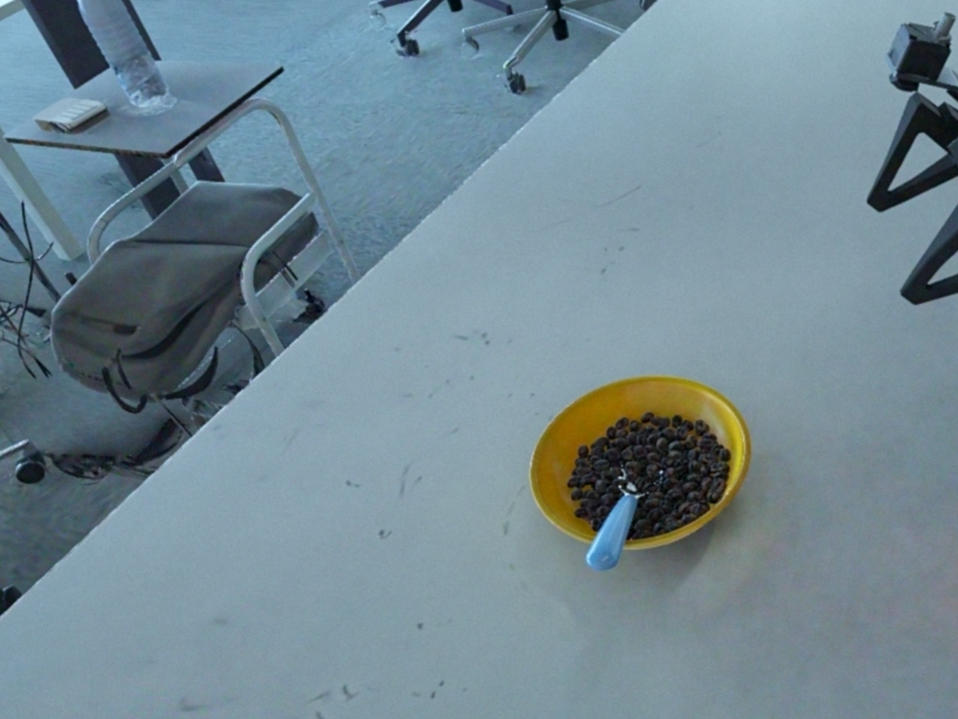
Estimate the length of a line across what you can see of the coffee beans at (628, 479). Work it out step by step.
Actual size ≈ 11.3 cm
Edge pixels: (571, 494), (731, 454)
Size in pixels = sqrt((731 - 571)^2 + (494 - 454)^2) = 165 px
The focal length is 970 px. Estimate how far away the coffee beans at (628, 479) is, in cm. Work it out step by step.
Depth = focal length * actual size / size in pixels = 970 * 11.3 / 165 = 66.4 cm
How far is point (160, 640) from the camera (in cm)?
67.9
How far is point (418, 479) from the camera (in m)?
0.749
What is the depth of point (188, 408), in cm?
193.7
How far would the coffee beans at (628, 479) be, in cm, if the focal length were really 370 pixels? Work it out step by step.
Depth = focal length * actual size / size in pixels = 370 * 11.3 / 165 = 25.3 cm
